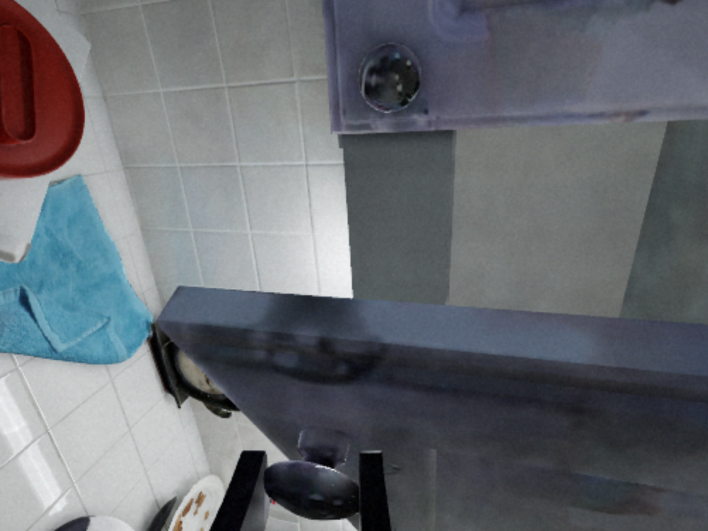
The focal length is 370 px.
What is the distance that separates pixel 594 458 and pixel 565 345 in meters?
0.04

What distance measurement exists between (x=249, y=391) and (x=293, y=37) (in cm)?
51.2

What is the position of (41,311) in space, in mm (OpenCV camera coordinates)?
(-424, 62, 512)

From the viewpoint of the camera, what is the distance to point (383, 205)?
0.25 m

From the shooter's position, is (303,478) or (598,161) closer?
(303,478)

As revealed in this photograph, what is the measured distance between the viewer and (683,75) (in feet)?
0.57

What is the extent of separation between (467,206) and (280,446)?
426 millimetres

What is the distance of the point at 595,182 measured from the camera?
0.46 meters

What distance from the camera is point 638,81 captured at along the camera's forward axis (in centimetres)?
17.9

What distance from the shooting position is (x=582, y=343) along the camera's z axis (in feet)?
0.26

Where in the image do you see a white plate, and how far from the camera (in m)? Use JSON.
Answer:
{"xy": [191, 526], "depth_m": 0.853}

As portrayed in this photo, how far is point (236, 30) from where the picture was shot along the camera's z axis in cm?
50.8

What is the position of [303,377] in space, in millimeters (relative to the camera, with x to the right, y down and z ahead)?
(-13, 29, 96)

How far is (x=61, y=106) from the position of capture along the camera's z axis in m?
0.29

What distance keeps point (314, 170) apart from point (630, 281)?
455 mm

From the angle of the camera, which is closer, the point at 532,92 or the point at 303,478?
the point at 303,478

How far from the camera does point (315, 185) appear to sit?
56.7 cm
